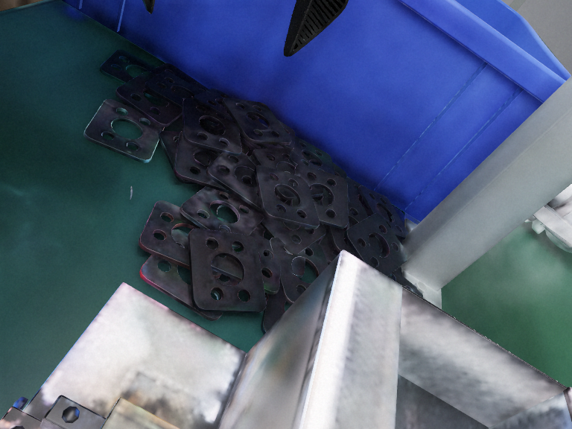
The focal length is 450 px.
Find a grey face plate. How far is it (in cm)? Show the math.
Position in the image: (134, 117)
Opposite edges: (93, 117), (157, 144)
Size in pixels = √((157 − 93)² + (144 − 117)²) = 69 px
True size ≈ 5.2 cm
Distance from the camera = focal length × true size ÷ size in pixels = 450 × 5.2 ÷ 69 = 33.9 cm
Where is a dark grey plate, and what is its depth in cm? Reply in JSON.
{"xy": [229, 302], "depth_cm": 28.8}
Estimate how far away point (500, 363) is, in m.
0.152
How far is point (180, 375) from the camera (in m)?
0.164
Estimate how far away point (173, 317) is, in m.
0.178
